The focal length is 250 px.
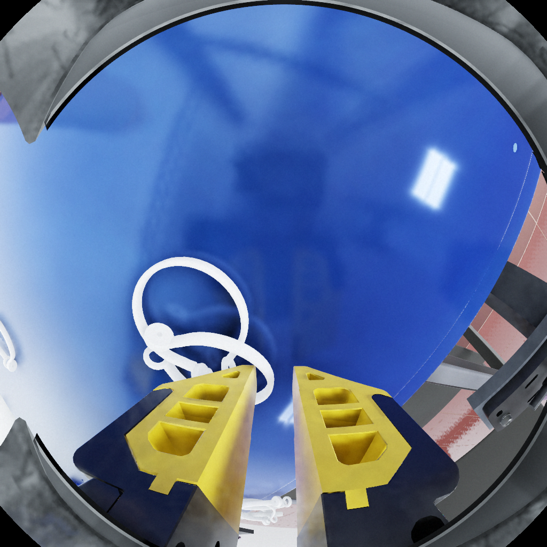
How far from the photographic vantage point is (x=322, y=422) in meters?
0.05

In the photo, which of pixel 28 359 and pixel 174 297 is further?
pixel 28 359

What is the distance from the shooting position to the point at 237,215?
7.7 centimetres

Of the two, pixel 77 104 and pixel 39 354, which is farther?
pixel 39 354

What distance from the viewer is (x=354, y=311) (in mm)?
89

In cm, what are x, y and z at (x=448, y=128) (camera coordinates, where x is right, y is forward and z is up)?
(6.2, 6.1, 5.1)

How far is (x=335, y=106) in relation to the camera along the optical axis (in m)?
0.06

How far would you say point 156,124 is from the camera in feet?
0.22

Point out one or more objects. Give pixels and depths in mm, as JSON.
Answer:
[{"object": "white plastic curtain ring", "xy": [162, 341], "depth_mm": 83}, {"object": "open white curtain ring", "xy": [273, 502], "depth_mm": 155}]

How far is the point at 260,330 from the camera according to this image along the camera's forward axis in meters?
0.09

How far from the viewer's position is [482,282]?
0.08 m

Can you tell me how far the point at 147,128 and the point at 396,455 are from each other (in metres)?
0.11

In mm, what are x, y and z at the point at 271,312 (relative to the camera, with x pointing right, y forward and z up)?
(-1, 90, -14)

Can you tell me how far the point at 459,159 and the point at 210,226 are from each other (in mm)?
93

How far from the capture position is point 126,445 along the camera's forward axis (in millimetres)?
34

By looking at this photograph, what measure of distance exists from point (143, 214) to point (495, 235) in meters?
0.14

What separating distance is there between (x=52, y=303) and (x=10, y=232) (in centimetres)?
5.0
